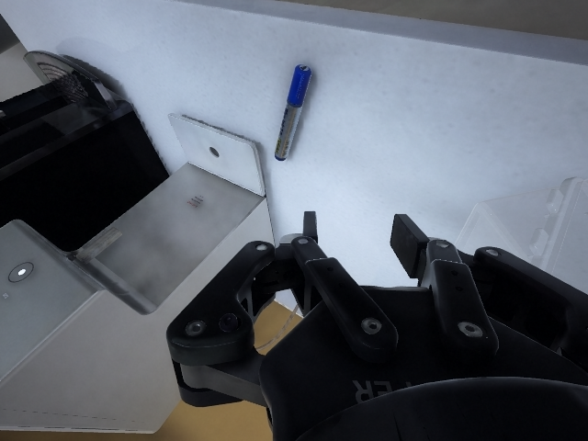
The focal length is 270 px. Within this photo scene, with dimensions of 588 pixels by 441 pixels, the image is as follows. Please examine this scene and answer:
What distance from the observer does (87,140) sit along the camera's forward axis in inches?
18.81

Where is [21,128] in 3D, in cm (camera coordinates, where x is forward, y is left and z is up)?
(44.3, 44.3, 15.0)

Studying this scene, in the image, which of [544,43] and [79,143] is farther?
[79,143]

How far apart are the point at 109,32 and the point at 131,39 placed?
52 millimetres

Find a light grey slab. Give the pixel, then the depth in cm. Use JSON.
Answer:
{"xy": [260, 165], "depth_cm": 41.6}

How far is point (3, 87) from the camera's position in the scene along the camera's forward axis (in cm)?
92.3

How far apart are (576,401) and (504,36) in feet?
0.850

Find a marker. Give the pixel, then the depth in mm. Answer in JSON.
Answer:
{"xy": [288, 128], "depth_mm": 315}

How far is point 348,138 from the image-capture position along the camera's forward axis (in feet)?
0.986

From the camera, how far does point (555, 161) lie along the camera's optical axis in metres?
0.210

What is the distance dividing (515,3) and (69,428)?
0.654 metres

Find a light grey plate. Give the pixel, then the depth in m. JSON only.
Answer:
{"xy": [235, 158], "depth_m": 0.410}

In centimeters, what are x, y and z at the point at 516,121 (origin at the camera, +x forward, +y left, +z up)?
(20.6, -16.9, 7.5)

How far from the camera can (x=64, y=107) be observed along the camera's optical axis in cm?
48.1

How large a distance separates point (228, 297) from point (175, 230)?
0.362 meters

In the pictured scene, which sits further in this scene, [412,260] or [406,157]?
[406,157]

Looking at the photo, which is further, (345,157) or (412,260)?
(345,157)

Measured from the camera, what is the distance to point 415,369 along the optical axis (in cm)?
6.8

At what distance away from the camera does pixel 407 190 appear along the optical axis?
305mm

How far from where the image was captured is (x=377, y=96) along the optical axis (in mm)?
251
